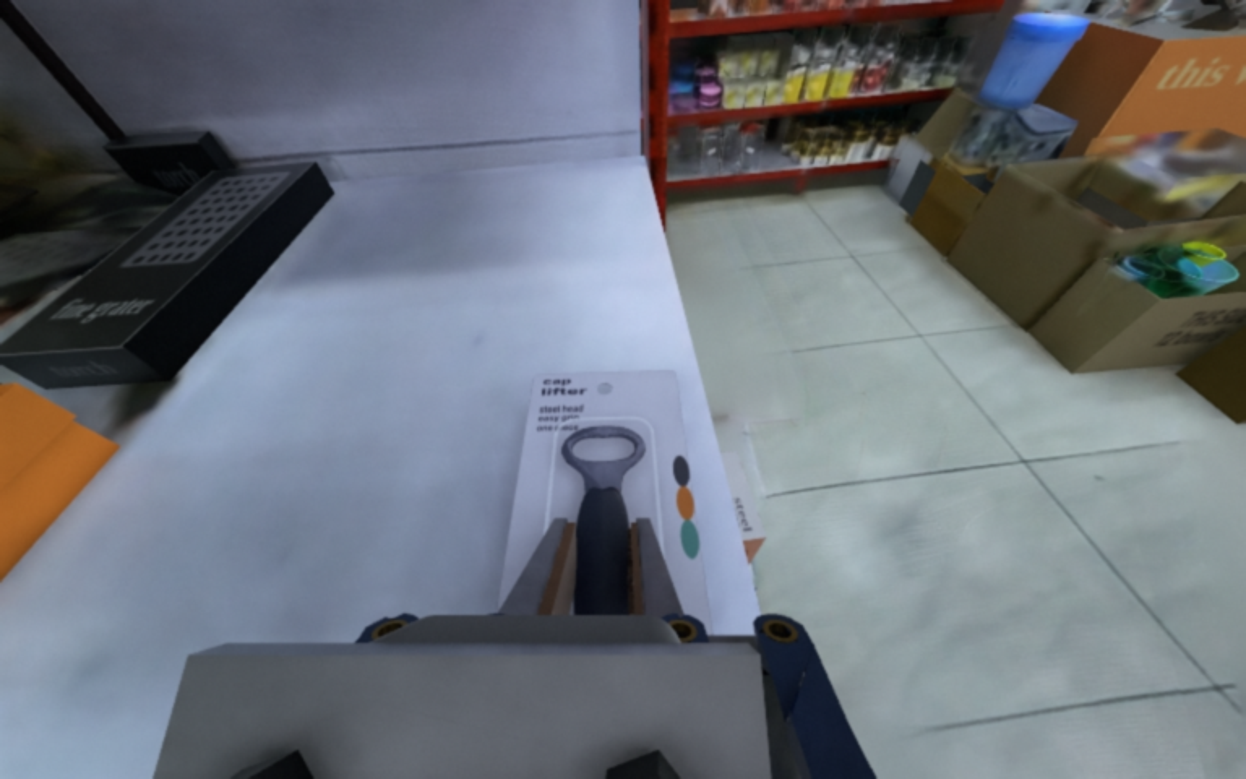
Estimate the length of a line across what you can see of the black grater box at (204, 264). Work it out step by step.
Physical size ≈ 26.0 cm
Opposite edges: (51, 389), (321, 170)
Apparent size = √((321 - 51)² + (389 - 170)²) = 348 px
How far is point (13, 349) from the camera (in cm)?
24.0
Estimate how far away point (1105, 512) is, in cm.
111.8
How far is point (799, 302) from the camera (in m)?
1.721
